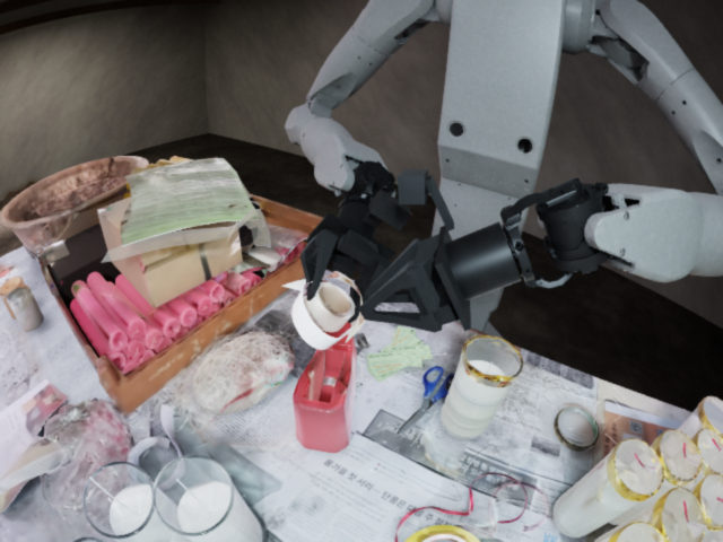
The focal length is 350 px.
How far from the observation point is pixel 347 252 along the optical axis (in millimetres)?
423

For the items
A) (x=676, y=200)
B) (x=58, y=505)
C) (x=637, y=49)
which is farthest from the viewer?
(x=637, y=49)

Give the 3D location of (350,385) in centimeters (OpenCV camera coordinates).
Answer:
(-1.4, 15.0, 43.5)

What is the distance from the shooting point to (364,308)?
0.335 metres

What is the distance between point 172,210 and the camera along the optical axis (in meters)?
0.491

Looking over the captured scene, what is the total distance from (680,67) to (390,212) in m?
0.549

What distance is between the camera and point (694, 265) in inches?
9.69

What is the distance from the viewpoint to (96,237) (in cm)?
64.7

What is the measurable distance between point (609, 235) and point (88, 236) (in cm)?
95.6

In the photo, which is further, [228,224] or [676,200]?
[228,224]

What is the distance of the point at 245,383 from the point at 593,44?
0.846 meters

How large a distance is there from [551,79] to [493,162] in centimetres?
17.7

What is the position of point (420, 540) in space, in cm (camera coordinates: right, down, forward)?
(7.1, 32.4, 32.4)

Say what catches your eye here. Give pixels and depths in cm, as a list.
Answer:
- sticker roll [341,304]: 42.4 cm
- wrapped candle [578,508]: 29.1 cm
- white candle [200,487]: 28.4 cm
- red tape dispenser [324,413]: 38.1 cm
- glass candle [480,375]: 37.6 cm
- brown crate [149,383]: 46.1 cm

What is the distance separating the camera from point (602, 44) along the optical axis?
424mm

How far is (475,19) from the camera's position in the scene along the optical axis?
428 millimetres

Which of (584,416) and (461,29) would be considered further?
(584,416)

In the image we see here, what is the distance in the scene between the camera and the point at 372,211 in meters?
0.377
